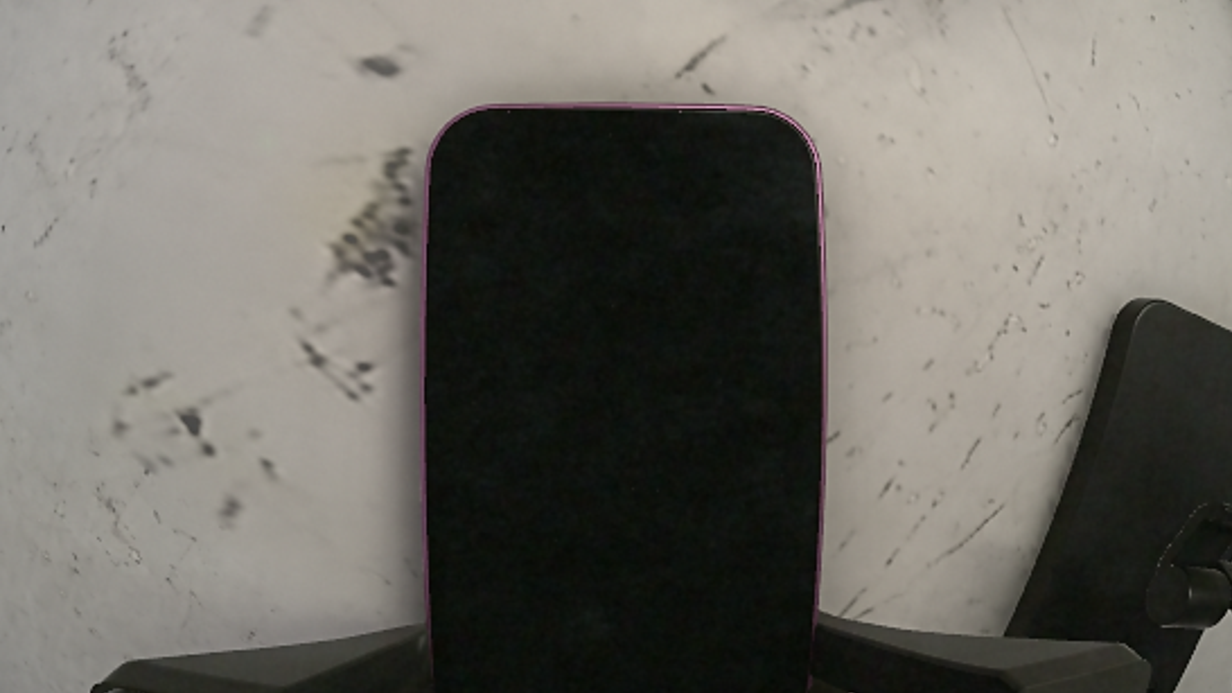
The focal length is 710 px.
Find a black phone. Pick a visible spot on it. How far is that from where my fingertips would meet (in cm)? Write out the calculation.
Where the fingertips would meet: pixel (619, 662), depth ~ 12.8 cm
Black phone: pixel (687, 272), depth ~ 12.1 cm
Ahead = object depth - fingertip depth = 12.1 - 12.8 = -0.7 cm
Right of the fingertips ~ 1.1 cm
Down from the fingertips ~ -7.7 cm
Distance = sqrt(ahead**2 + right**2 + down**2) = sqrt((-0.7)**2 + 1.1**2 + (-7.7)**2) = 7.8 cm
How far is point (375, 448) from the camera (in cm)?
13.6
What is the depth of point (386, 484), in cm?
13.6
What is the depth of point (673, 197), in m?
0.122
